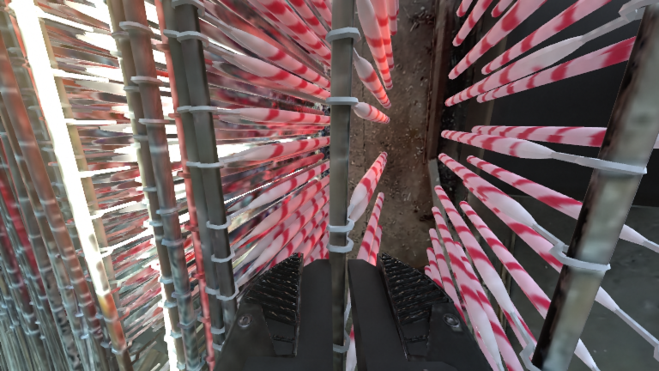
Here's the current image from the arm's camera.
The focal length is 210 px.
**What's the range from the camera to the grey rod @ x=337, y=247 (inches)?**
Approx. 4.6 inches.

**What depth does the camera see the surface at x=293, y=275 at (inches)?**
Approx. 4.1 inches.

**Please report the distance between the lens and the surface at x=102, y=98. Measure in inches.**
Approx. 9.4 inches.

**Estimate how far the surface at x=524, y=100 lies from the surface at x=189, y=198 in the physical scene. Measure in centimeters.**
Approx. 56.4 centimeters.

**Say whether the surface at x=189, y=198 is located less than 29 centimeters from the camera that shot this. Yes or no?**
Yes.

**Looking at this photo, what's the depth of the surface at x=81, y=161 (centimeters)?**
Approx. 20.2 centimeters.

